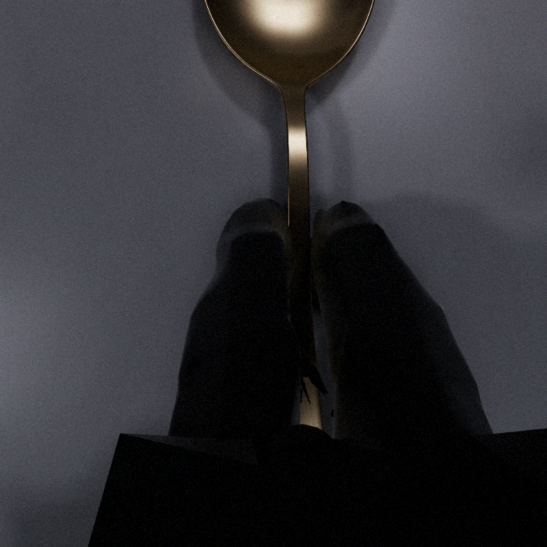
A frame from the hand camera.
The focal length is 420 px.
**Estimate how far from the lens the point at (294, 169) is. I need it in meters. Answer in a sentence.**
The depth of the point at (294, 169) is 0.098 m.

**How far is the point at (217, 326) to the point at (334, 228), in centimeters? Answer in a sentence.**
Between the point at (217, 326) and the point at (334, 228), the distance is 3.0 cm.

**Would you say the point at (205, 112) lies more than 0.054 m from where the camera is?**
Yes.

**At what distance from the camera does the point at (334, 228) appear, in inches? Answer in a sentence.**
In this image, the depth of the point at (334, 228) is roughly 3.1 in.

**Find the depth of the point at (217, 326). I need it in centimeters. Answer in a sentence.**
From the viewpoint of this photo, the point at (217, 326) is 6.0 cm away.

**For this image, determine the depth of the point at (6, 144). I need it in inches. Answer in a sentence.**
Relative to the camera, the point at (6, 144) sits at a depth of 4.5 in.

